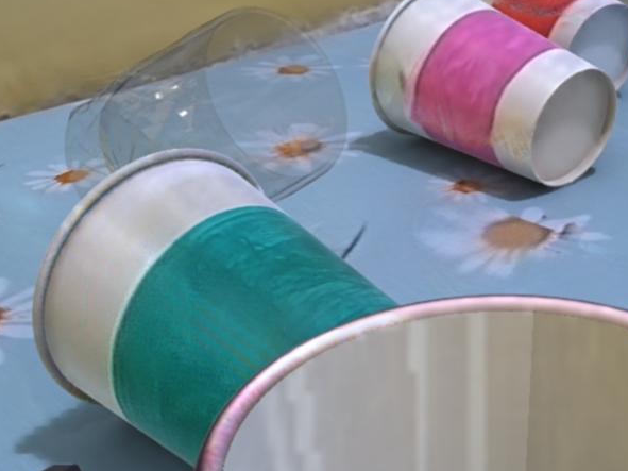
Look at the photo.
> does the white paper cup at <505, 97> sit further than 20 cm away from the lens
yes
> Give me the range from the camera to the point at <594, 50>.
50.4 cm
> Need to know if the point at <30, 314> is further from the camera than the point at <230, 382>.
yes
> I want to know how far the point at <30, 314> is from the white paper cup at <505, 97>.
20.2 cm
> What's the z-distance of the point at <134, 164> from the camera?
25.6 cm
> How far does the point at <241, 298> lie from the point of view of this shot?
22.4 cm
> How far is it from the point at <594, 50> over to the point at <134, 164>?
32.1 cm
